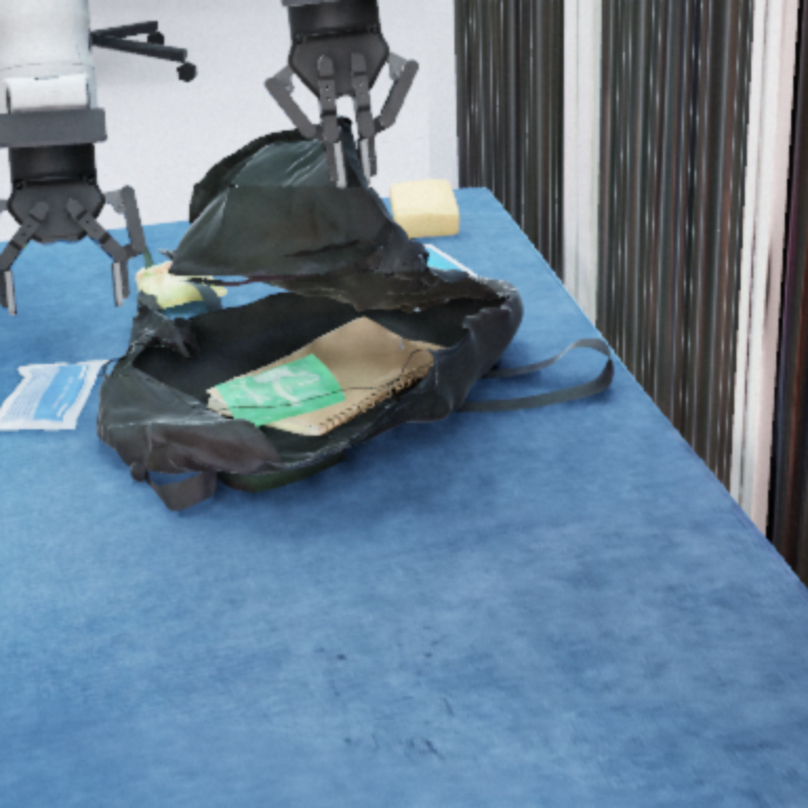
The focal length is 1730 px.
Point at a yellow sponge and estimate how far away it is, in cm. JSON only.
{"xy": [411, 200], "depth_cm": 190.3}
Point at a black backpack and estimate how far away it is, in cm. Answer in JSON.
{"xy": [287, 205], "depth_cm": 149.1}
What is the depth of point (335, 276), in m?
1.453
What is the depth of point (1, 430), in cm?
153.5
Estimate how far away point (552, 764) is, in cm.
109.4
